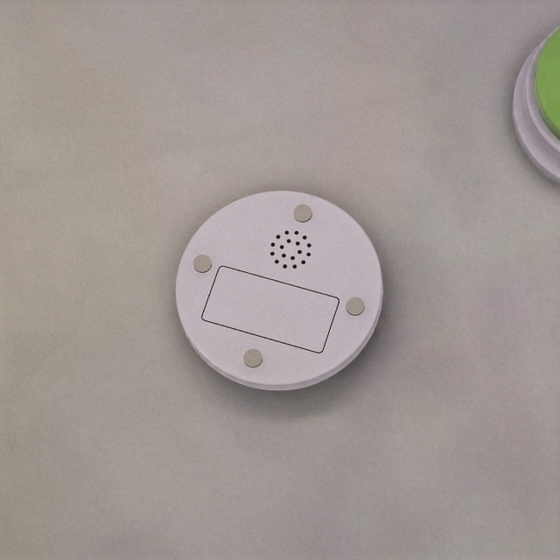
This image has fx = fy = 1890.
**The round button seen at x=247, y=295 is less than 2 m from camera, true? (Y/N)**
Y.

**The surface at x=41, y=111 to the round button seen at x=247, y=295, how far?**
Roughly 0.156 m.

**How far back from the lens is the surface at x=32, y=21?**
Roughly 0.902 m.

